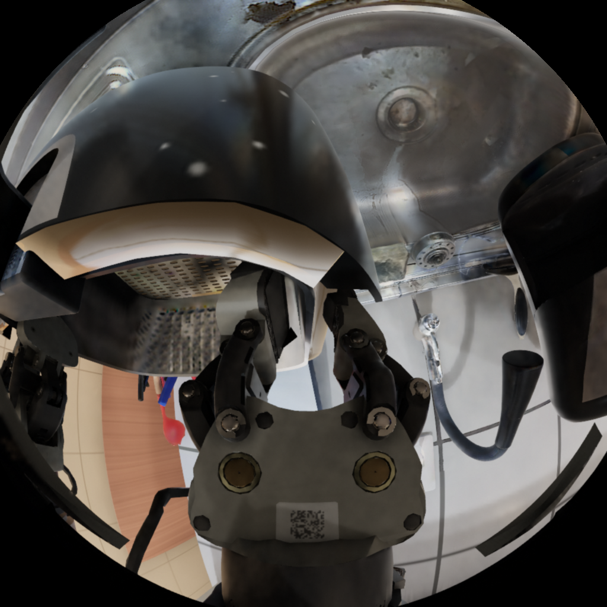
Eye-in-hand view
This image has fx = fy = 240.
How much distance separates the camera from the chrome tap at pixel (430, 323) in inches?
Maybe 13.0in.
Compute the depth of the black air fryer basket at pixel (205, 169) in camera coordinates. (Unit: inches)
Maybe 1.6in.
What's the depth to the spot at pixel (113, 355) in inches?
The depth is 7.6in.
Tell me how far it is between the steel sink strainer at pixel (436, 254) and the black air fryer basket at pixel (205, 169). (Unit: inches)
It comes to 14.4in.
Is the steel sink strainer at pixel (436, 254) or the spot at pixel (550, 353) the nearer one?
Looks like the spot at pixel (550, 353).
